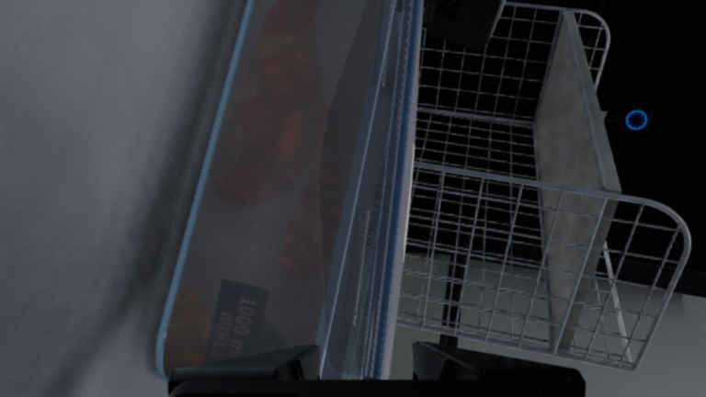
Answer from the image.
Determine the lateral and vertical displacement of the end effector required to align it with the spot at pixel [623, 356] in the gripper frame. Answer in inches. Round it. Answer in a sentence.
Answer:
To line the gripper up with the spot at pixel [623, 356] in its own frame, it should move 8 inches right and 4 inches down.
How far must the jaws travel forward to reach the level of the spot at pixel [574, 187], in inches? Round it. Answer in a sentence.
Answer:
Projected onto the approach axis, the distance from the fingertips to the spot at pixel [574, 187] comes to 8 inches.
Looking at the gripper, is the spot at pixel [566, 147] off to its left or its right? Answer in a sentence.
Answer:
To center on the spot at pixel [566, 147], the arm must translate right.
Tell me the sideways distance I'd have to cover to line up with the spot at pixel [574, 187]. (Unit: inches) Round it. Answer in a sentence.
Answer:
To line the gripper up with the spot at pixel [574, 187], it needs to move 5 inches right.
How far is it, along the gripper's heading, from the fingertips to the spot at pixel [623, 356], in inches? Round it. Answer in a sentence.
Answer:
Counting only the direction the gripper points, the spot at pixel [623, 356] is ahead of the jaw tips by 10 inches.
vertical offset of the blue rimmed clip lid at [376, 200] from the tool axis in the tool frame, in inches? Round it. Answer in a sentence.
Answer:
The gripper's vertical error to the blue rimmed clip lid at [376, 200], expressed in its own frame, is 2 inches up.
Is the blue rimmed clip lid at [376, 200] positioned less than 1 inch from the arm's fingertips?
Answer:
No.
